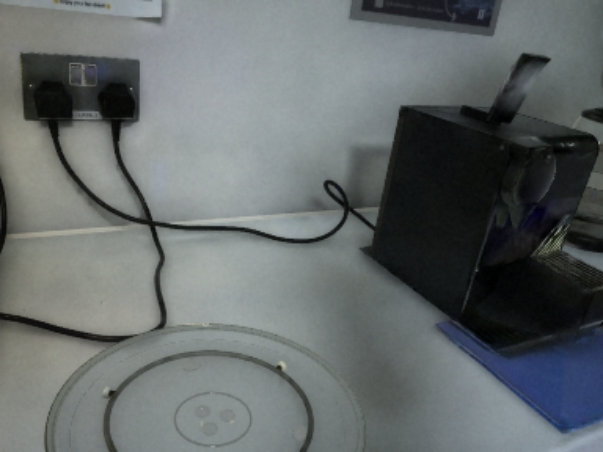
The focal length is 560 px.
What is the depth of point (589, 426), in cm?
56.4
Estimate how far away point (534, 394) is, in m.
0.59
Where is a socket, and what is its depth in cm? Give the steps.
Pixel: (35, 68)
Endpoints: (79, 120), (80, 55)
Size in pixels = √((80 − 79)² + (120 − 55)²) = 65 px
Physical size ≈ 8.4 cm
Depth = focal length × physical size / size in pixels = 560 × 8.4 / 65 = 72.4 cm
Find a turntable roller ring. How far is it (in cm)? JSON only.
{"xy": [280, 372], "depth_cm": 54.8}
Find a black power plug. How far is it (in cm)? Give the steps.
Pixel: (46, 105)
Endpoints: (39, 117), (70, 93)
Size in pixels = √((70 − 39)² + (117 − 93)²) = 39 px
Physical size ≈ 4.9 cm
Depth = focal length × physical size / size in pixels = 560 × 4.9 / 39 = 70.4 cm
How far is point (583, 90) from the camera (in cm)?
122.0
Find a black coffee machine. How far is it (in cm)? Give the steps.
Pixel: (478, 167)
Endpoints: (463, 105), (506, 352)
Size in pixels = √((506 − 463)² + (352 − 105)²) = 251 px
Physical size ≈ 31.9 cm
Depth = focal length × physical size / size in pixels = 560 × 31.9 / 251 = 71.2 cm
